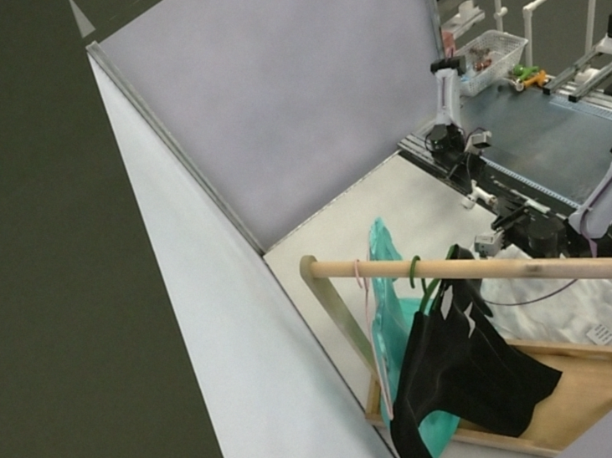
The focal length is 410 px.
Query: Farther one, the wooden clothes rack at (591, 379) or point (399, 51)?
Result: point (399, 51)
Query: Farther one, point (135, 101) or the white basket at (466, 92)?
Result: white basket at (466, 92)
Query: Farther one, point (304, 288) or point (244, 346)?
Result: point (304, 288)
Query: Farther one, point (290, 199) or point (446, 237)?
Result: point (290, 199)
